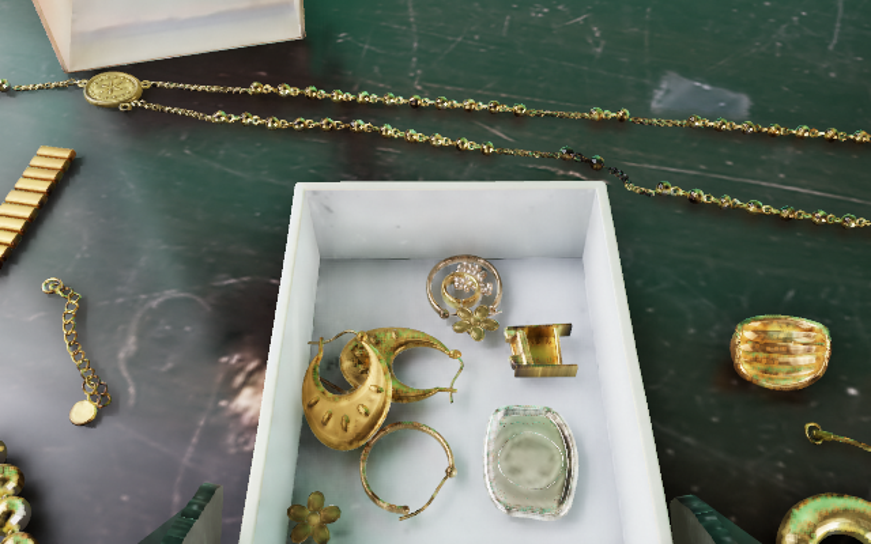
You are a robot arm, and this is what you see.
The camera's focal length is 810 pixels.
To grasp the oval gold earring near (x=800, y=358), the gripper must open about 2 cm.
